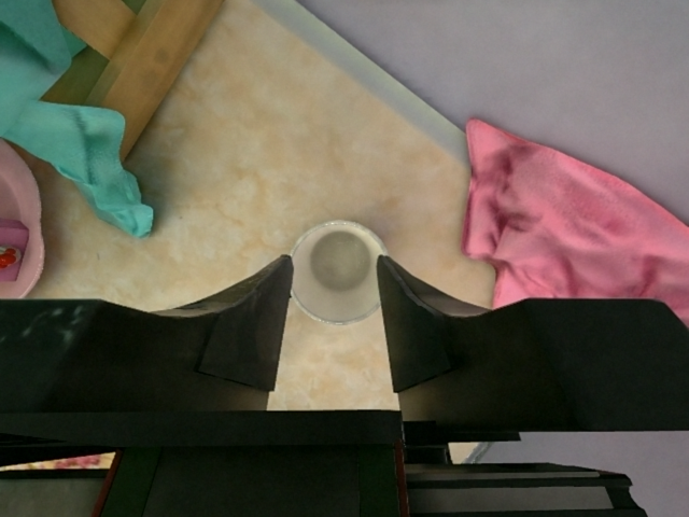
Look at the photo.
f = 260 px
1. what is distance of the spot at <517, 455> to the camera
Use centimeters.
Around 36.7 cm.
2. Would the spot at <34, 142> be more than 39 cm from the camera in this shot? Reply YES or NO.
NO
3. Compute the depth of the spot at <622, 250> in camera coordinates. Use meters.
The spot at <622, 250> sits about 0.231 m away.
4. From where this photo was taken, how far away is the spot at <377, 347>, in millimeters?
I'd say 327 mm.
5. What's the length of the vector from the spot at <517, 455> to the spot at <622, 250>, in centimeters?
It comes to 31.7 cm.
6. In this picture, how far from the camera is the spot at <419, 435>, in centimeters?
6.8 cm from the camera.
